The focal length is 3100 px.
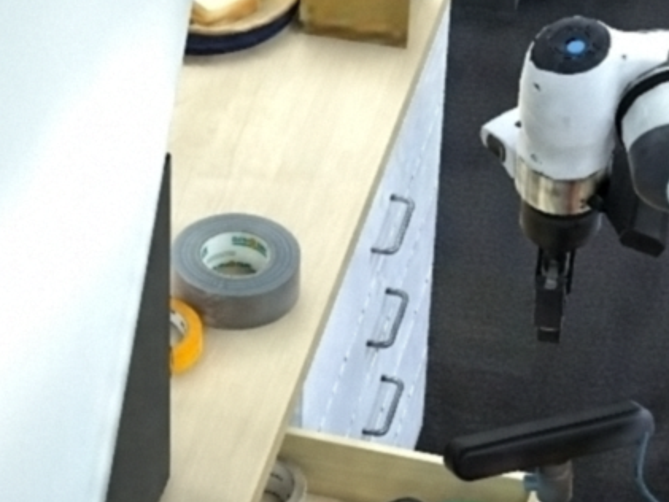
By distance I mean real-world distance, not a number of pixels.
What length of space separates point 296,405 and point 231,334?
10.7 cm

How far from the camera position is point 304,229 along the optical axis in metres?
3.444

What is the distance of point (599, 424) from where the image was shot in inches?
98.38

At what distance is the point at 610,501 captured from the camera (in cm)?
439.6

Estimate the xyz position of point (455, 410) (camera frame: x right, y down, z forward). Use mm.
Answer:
(176, 233, 4533)

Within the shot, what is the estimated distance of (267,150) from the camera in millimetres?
3554

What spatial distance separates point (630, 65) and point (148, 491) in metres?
0.671

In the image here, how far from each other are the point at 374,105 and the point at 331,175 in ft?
0.474

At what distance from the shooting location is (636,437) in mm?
2509

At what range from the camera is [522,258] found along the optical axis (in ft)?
15.788

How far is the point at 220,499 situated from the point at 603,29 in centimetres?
68.6

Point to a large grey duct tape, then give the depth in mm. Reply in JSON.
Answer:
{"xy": [270, 266], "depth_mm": 3316}

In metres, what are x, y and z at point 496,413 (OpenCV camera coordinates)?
(0.237, 0.238, 4.531)

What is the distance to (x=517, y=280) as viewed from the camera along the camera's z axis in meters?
4.770

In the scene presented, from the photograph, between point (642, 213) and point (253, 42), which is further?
point (253, 42)

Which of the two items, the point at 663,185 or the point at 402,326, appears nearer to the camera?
the point at 663,185

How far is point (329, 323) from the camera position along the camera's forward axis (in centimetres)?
340.6

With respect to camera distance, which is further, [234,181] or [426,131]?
[426,131]
